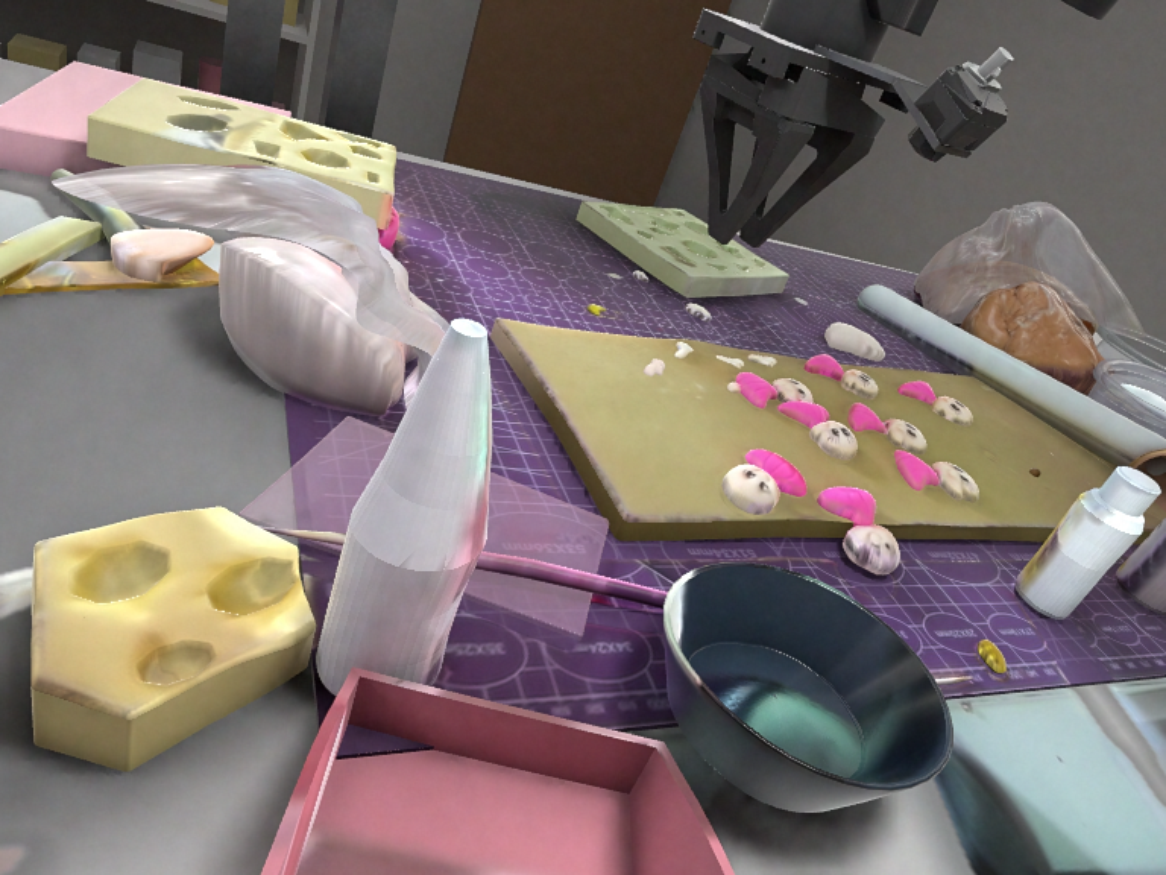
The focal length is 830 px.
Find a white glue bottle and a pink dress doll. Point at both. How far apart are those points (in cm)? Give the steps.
White glue bottle: at (400, 602), depth ≈ 18.2 cm
Pink dress doll: at (881, 544), depth ≈ 32.7 cm
Offset in the image plane ≈ 15.7 cm
Depth offset = 32.7 − 18.2 = 14.5 cm
Distance = √(offset in the image plane² + depth offset²) = √(15.7² + 14.5²) = 21.4 cm
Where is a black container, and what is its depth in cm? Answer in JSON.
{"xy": [869, 711], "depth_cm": 24.4}
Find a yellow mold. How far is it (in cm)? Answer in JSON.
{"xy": [185, 638], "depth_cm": 18.4}
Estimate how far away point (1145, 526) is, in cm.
43.0
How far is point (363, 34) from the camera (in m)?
0.768
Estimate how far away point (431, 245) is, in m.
0.458
